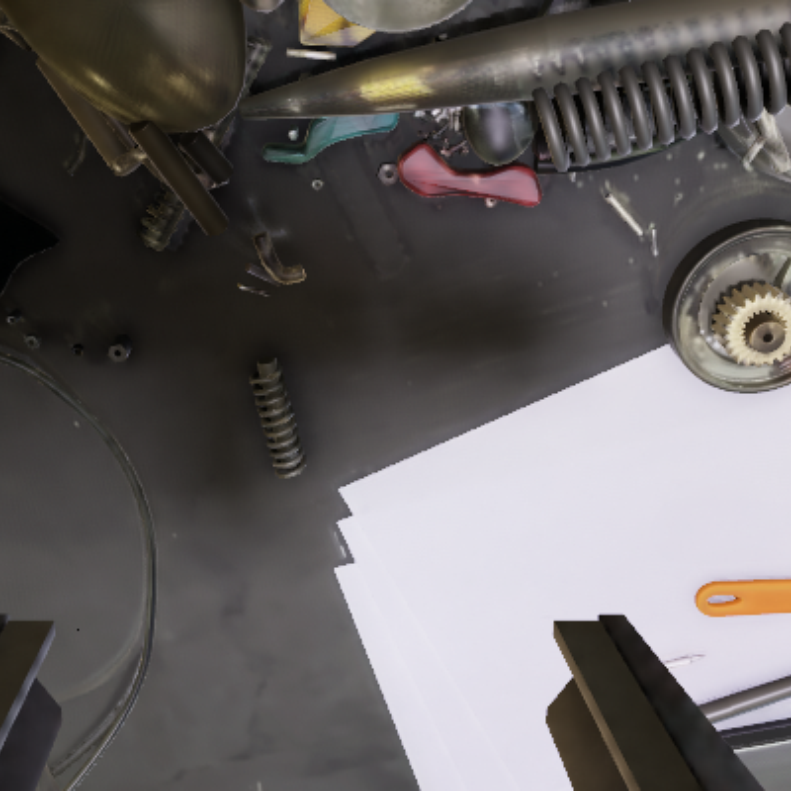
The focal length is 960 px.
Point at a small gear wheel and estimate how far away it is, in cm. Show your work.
Pixel: (746, 337)
Edges: (732, 357), (784, 292)
Apparent span = √((784 − 732)² + (357 − 292)²) = 83 px
True span ≈ 3.0 cm
Depth = focal length × true span / apparent span = 960 × 3.0 / 83 = 34.7 cm
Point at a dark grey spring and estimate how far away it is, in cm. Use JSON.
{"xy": [275, 398], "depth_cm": 38.3}
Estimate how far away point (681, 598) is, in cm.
44.0
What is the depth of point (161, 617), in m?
0.455
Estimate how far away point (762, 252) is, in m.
0.361
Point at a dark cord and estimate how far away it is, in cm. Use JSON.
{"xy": [60, 392], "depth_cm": 39.4}
